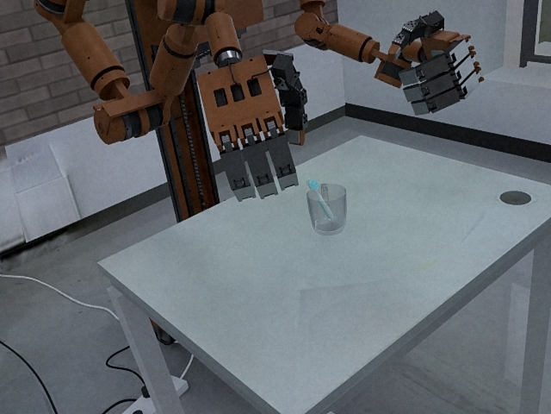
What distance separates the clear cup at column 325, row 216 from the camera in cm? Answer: 114.4 cm
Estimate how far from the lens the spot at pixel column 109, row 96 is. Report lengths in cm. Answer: 125.2 cm
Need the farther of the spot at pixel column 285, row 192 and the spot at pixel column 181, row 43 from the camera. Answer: the spot at pixel column 285, row 192
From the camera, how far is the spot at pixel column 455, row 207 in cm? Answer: 121.4 cm
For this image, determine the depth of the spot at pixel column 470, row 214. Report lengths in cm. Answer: 118.2 cm
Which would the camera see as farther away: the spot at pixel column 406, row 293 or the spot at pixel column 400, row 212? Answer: the spot at pixel column 400, row 212
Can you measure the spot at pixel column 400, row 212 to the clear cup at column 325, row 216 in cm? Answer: 18.5 cm
